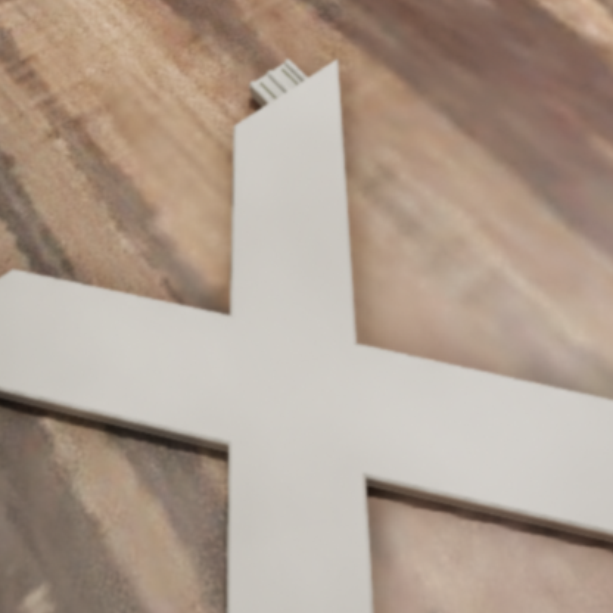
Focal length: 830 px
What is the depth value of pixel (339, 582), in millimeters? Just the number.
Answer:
185
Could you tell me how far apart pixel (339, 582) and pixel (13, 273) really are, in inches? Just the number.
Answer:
4.5
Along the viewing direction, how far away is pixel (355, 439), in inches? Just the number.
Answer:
7.8
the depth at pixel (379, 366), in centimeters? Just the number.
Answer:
20.5
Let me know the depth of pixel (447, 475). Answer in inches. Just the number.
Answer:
7.6
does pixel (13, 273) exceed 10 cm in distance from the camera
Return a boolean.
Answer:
true
